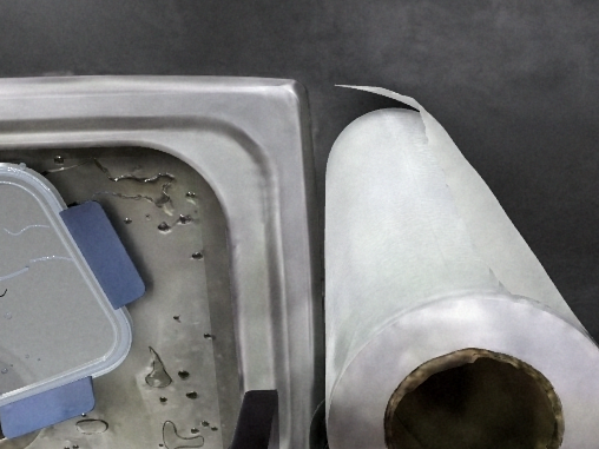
Can you tell how far the white paper towel roll at pixel (468, 372) is from the camera?
a. 20 centimetres
b. 13 centimetres
a
Which is further into the scene, the surface at (294, 321) or the surface at (347, 22)?
a. the surface at (294, 321)
b. the surface at (347, 22)
a
Which of the surface at (472, 440) and the surface at (531, 329) is the camera farther from?
a. the surface at (472, 440)
b. the surface at (531, 329)
a
In this picture, how far from the camera is the surface at (429, 416)?
a. 19 centimetres
b. 33 centimetres
c. 59 centimetres
a
